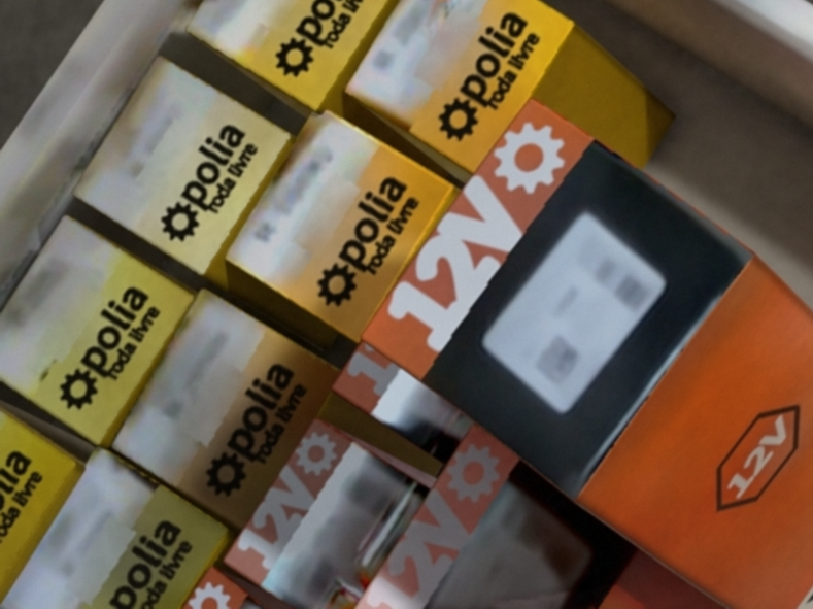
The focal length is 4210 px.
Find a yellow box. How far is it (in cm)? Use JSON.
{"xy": [190, 198], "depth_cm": 122.0}
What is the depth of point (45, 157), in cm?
125.4
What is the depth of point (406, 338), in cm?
107.2
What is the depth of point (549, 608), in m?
1.114
